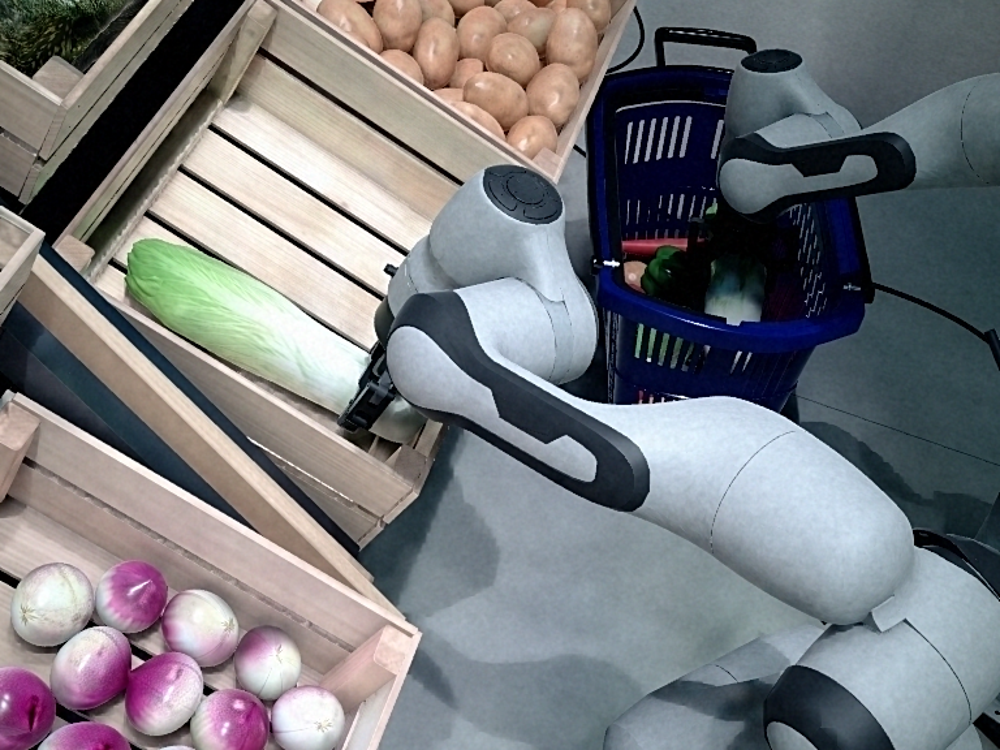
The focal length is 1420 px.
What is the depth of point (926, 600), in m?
0.945
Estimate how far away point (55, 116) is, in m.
1.024
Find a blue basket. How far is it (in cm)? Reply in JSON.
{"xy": [772, 345], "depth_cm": 161.2}
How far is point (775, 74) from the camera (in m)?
1.586
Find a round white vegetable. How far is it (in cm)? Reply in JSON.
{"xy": [55, 598], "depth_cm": 108.4}
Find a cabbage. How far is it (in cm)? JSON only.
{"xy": [244, 323], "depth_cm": 131.3}
